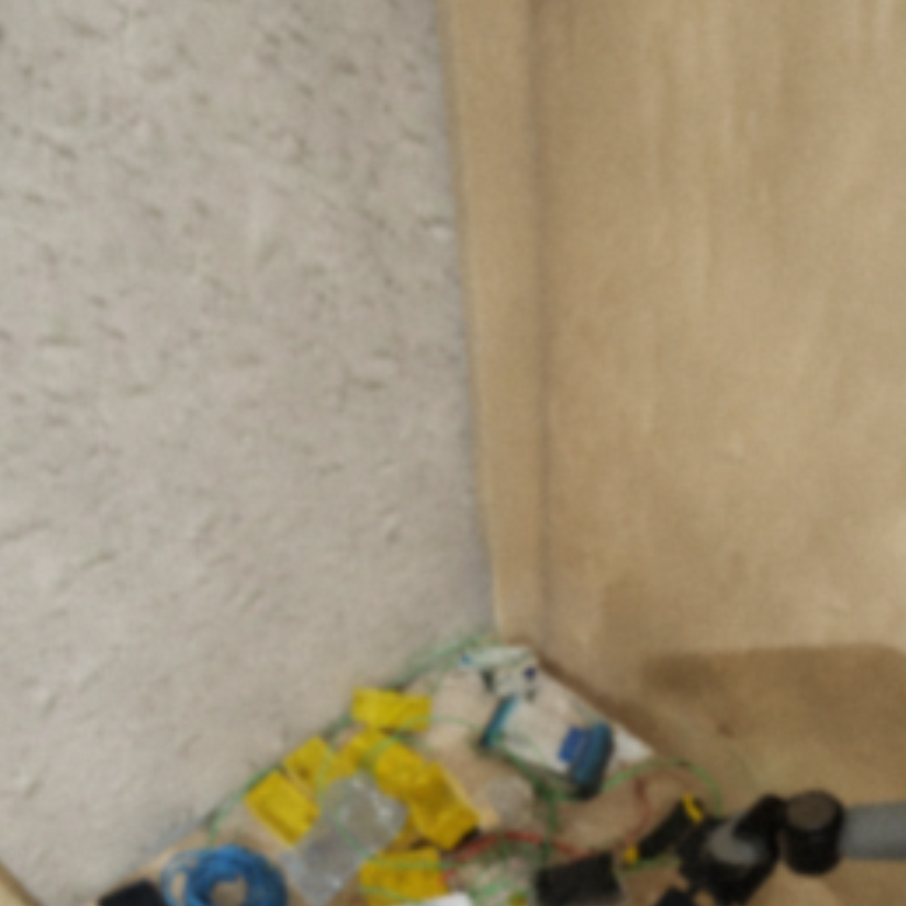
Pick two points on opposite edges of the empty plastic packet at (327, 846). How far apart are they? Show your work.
True size ≈ 16.2 cm
Endpoints: (293, 881), (381, 794)
Size in pixels = √((381 - 293)² + (881 - 794)²) = 124 px
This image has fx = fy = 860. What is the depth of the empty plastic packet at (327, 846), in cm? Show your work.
Distance from the camera = focal length · true size / size in pixels = 860 · 16.2 / 124 = 112.4 cm
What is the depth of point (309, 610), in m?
1.097
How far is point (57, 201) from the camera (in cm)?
62.6
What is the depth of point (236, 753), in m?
1.146
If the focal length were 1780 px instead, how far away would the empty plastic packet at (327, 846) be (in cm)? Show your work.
Distance from the camera = focal length · true size / size in pixels = 1780 · 16.2 / 124 = 232.5 cm
